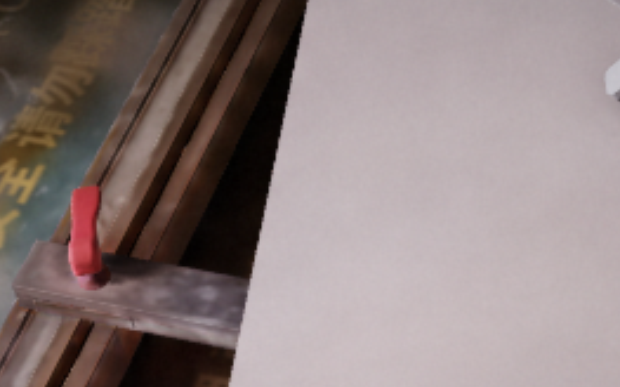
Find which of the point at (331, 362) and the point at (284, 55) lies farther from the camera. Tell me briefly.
My answer is the point at (284, 55).
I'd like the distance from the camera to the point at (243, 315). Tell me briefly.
826 millimeters.
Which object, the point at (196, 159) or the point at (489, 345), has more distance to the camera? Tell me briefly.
The point at (196, 159) is farther.
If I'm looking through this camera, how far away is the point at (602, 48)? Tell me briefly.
Roughly 908 millimeters.
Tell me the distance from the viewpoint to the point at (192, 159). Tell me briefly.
Maybe 937 millimeters.
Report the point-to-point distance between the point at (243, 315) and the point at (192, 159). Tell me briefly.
Close to 137 millimeters.
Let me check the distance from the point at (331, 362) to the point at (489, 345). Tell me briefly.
Straight line: 71 millimeters.
